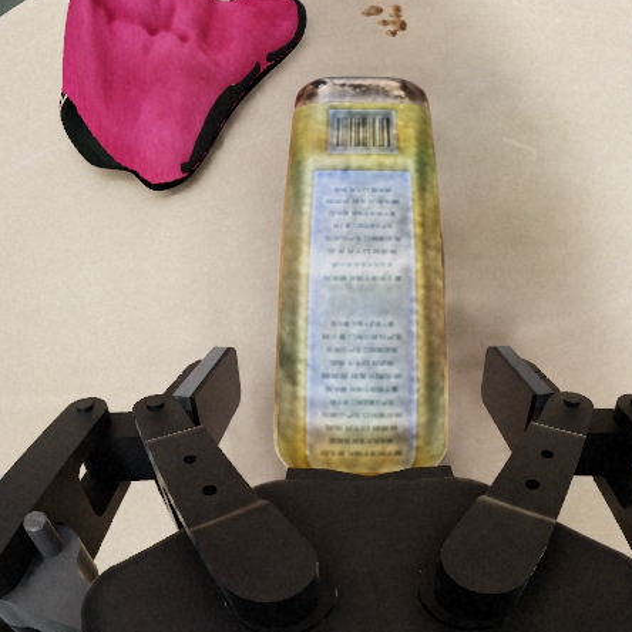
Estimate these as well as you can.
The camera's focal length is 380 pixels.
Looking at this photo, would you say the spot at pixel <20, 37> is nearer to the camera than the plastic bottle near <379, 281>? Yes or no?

No

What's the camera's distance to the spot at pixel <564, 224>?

17.6 centimeters

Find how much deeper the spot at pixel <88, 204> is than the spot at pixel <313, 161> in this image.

7.8 centimeters

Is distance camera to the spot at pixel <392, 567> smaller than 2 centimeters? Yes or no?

No

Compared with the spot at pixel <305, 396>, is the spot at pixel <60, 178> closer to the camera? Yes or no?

No

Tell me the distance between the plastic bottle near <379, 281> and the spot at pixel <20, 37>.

50.3 centimeters

